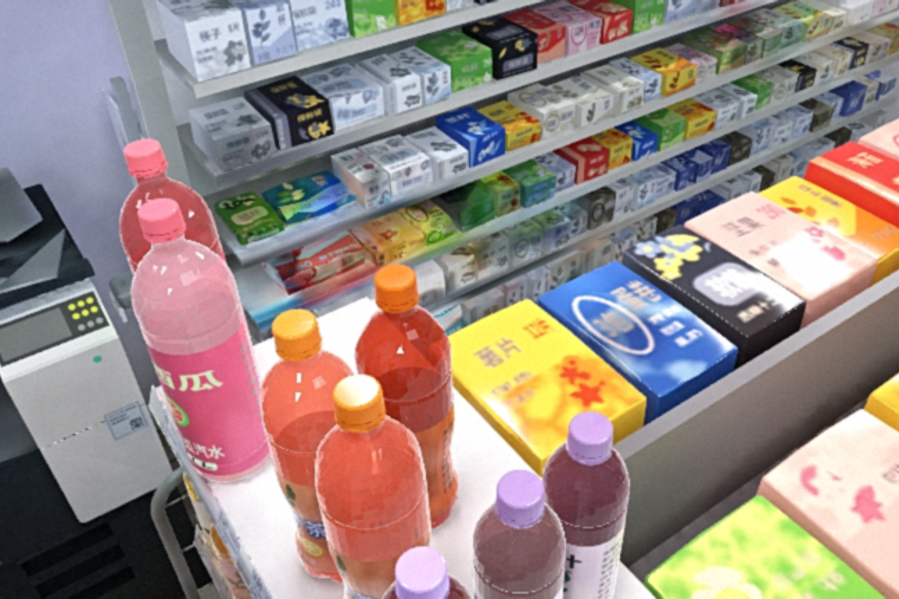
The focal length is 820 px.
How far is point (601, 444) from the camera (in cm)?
54.7
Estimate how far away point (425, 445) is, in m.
0.655
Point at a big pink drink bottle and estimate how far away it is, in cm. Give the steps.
Pixel: (211, 409)
Opposite edges: (156, 373), (250, 342)
Size in pixels = √((250 − 156)² + (373 − 342)²) = 99 px
Actual size ≈ 8.0 cm
Depth = focal length × actual size ÷ size in pixels = 820 × 8.0 ÷ 99 = 66.3 cm
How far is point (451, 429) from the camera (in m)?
0.674
